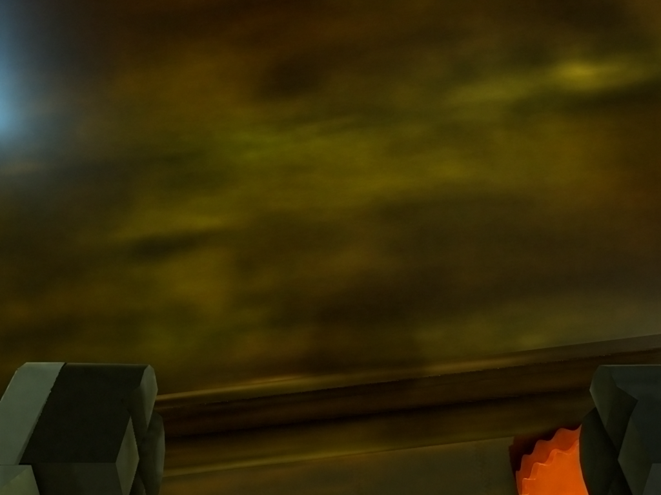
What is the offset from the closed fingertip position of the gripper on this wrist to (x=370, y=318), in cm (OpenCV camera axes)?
(0.3, -0.4, 6.6)

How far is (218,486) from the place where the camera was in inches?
6.91

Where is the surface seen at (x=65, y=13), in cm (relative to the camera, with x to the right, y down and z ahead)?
(-6.1, -5.4, 17.8)

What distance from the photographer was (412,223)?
6.46 inches

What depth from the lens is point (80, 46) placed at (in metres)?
0.176

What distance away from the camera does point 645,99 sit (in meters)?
0.165

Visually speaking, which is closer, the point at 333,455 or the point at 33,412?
the point at 33,412

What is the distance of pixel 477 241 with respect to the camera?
163 mm

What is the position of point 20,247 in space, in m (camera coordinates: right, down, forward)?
(-0.068, 0.000, 0.170)

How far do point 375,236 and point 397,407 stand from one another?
0.036 metres

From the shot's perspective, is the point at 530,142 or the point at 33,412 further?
the point at 530,142

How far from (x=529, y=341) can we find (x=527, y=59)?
6.1 cm

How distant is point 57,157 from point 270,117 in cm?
4.8

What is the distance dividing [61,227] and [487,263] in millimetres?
92

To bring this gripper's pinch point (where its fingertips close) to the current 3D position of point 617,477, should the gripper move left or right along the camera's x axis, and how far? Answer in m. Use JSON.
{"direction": "right", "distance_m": 0.027}

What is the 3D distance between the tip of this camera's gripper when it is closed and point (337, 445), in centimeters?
7.8

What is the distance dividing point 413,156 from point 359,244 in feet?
0.073

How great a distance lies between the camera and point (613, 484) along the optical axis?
0.285 feet

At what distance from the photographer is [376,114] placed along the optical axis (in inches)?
6.64

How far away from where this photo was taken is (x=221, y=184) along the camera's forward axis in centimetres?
16.9

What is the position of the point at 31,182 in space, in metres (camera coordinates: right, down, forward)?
(-0.066, -0.014, 0.172)

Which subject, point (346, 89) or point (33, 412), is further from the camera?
point (346, 89)

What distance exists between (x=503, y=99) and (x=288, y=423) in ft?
0.278

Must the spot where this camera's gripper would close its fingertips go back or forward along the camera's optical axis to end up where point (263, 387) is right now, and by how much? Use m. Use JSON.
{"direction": "forward", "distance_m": 0.065}

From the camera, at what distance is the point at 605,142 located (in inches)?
6.45
